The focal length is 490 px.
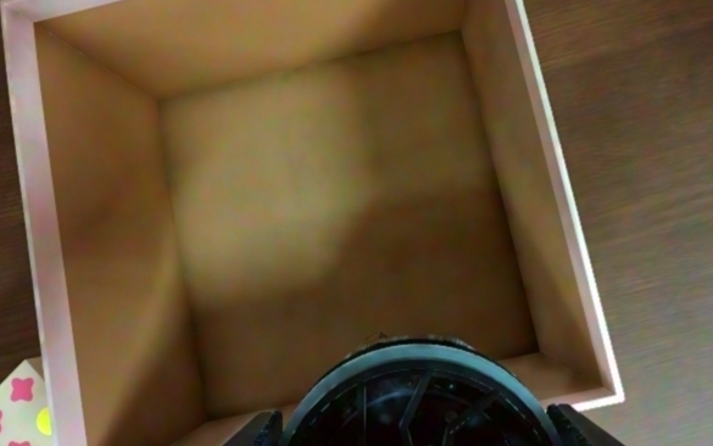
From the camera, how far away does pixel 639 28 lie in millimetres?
259

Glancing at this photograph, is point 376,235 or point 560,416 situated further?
point 376,235

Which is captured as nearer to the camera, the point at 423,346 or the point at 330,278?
the point at 423,346

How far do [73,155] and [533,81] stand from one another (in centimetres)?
18.3

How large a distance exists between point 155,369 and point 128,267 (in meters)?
0.048

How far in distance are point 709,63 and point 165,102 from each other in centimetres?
30.1

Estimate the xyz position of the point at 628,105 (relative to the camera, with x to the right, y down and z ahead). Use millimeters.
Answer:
(147, -64, 254)

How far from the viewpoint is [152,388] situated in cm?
22.5

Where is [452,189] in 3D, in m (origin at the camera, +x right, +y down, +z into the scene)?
(0.052, -0.018, 0.260)

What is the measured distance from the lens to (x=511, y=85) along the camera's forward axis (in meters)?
0.193

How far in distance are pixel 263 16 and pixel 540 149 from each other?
0.139 metres

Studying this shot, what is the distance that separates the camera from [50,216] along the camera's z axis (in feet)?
0.625

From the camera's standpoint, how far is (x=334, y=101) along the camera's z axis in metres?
0.276

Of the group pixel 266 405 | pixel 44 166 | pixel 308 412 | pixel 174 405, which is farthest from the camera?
pixel 266 405

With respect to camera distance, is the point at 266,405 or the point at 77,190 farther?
the point at 266,405

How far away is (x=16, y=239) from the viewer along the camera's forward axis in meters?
0.295

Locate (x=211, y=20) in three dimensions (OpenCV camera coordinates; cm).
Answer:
(-6.3, -9.0, 22.5)

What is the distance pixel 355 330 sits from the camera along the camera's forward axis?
0.845ft

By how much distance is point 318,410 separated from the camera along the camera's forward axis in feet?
0.266

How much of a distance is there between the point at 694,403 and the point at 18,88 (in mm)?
326

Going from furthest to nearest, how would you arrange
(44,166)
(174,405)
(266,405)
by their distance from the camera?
(266,405) → (174,405) → (44,166)

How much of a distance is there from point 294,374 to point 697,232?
22.3cm

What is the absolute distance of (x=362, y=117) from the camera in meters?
0.272
